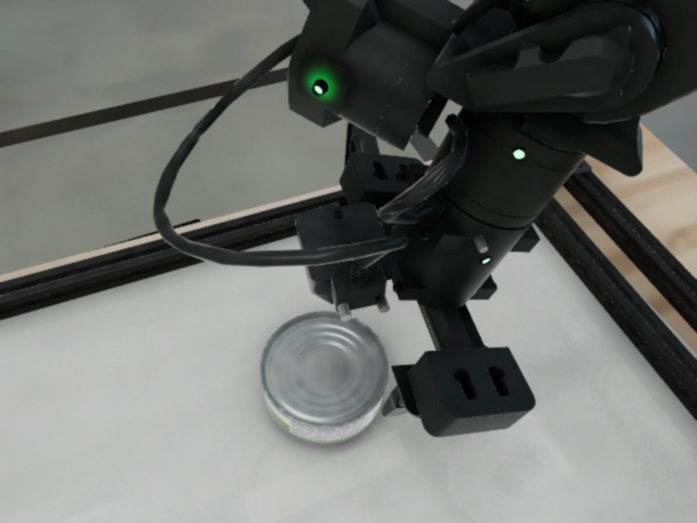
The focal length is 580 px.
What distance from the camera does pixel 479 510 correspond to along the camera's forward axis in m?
0.36

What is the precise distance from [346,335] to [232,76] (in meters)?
1.75

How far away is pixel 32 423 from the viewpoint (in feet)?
1.26

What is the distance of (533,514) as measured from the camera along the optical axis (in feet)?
1.20

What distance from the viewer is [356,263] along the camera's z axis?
0.828 feet

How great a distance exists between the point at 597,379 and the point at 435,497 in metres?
0.15

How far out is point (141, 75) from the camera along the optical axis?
76.54 inches

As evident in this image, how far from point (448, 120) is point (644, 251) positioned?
1.062ft

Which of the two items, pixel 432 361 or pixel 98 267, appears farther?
pixel 98 267

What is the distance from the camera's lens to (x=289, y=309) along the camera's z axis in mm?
450

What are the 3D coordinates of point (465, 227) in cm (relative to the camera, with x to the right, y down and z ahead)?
(5.4, -1.6, 26.5)

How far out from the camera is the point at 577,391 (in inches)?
16.55

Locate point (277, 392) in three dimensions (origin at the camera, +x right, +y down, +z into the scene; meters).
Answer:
(-0.046, 0.084, 0.372)

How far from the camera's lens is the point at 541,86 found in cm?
19.0

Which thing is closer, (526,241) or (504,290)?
(526,241)

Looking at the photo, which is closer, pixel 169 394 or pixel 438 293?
pixel 438 293

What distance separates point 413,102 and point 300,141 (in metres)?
1.58
